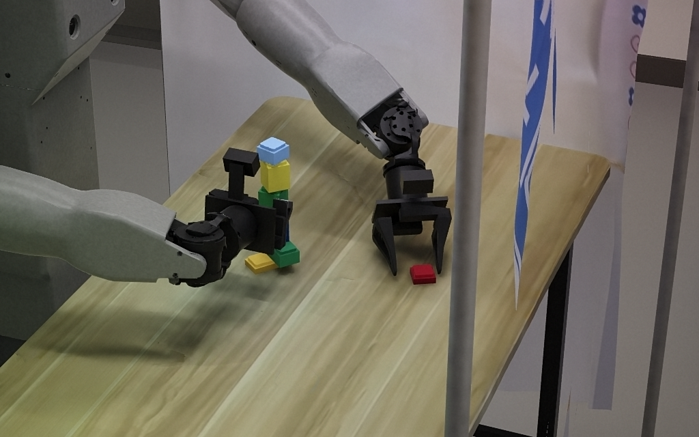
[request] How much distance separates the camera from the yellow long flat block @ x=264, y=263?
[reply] approx. 2.28 meters
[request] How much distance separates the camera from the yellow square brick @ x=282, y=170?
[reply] approx. 2.22 meters
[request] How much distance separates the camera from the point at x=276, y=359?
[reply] approx. 2.10 meters
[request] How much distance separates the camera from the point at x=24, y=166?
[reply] approx. 2.18 meters
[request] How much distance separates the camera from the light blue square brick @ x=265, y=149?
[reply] approx. 2.21 meters
